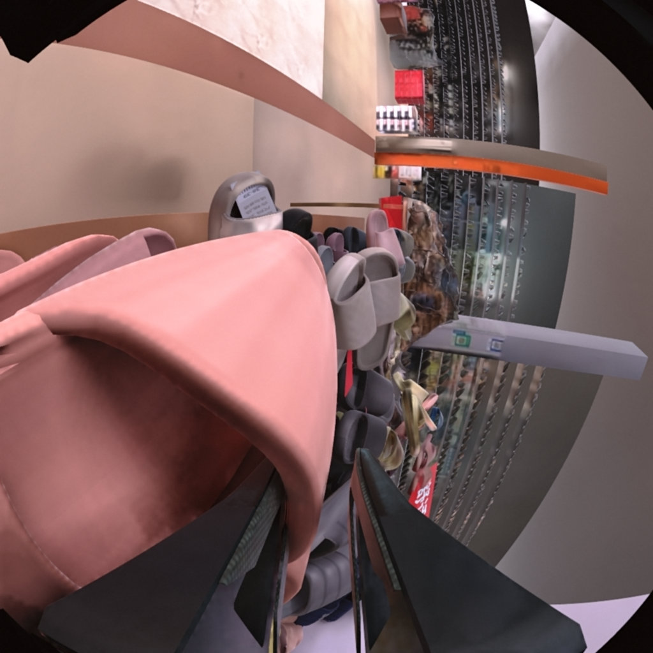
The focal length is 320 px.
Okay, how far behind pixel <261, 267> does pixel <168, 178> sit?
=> 112.0 cm.
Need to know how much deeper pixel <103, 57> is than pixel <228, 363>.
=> 63.5 cm.
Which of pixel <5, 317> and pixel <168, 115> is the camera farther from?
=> Pixel <168, 115>.
